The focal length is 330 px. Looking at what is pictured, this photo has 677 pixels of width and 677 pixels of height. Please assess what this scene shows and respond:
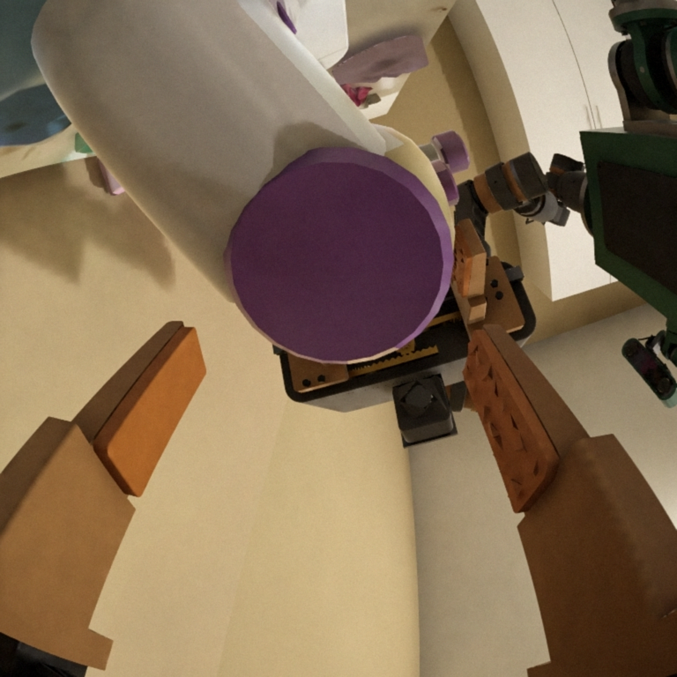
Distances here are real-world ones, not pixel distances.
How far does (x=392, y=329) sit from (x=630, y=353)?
628mm

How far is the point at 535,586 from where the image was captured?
0.102ft

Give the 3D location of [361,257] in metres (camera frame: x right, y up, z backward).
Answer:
(0.004, 0.015, -0.061)

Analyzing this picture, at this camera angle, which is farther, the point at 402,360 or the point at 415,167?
the point at 402,360

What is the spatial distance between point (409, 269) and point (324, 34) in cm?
15.9

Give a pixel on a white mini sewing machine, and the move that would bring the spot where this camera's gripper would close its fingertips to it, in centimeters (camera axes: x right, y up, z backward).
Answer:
[372,234], offset (0.8, 2.2, 0.9)

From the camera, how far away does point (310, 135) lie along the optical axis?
0.052 meters

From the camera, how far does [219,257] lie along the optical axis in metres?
0.065

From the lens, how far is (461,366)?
0.572 ft

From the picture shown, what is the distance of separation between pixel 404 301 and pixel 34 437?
0.067 m

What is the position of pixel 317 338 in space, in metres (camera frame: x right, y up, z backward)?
(-0.004, 0.000, -0.071)

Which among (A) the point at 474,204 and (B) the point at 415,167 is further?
(A) the point at 474,204

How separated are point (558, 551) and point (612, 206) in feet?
1.800

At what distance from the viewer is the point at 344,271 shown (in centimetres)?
6.2

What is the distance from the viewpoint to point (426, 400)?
0.140 m

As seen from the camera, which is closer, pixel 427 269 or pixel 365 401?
pixel 427 269

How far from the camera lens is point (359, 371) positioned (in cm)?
16.2

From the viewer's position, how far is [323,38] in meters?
0.126
